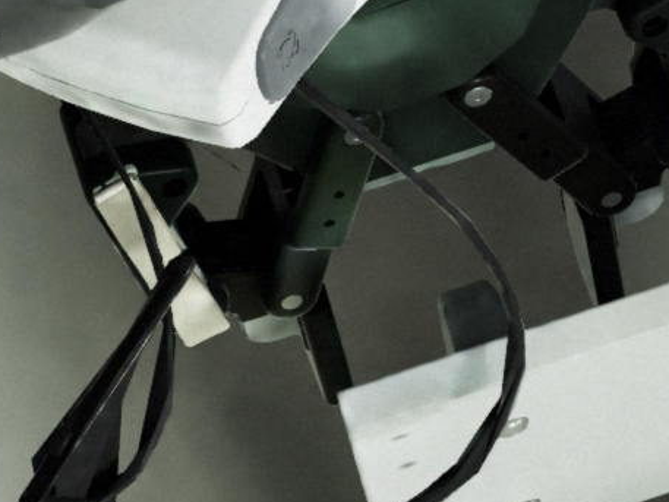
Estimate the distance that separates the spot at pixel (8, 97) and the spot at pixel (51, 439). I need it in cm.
About 92.4 centimetres, straight-line.
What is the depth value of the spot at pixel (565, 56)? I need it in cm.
194.7 centimetres from the camera.
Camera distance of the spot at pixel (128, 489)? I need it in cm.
Close to 192.0 centimetres.
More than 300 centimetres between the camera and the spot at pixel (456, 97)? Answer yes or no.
no
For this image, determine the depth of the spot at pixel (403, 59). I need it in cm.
108.4 centimetres, roughly.
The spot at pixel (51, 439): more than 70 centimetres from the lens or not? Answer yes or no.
yes
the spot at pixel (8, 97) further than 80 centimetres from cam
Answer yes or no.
yes
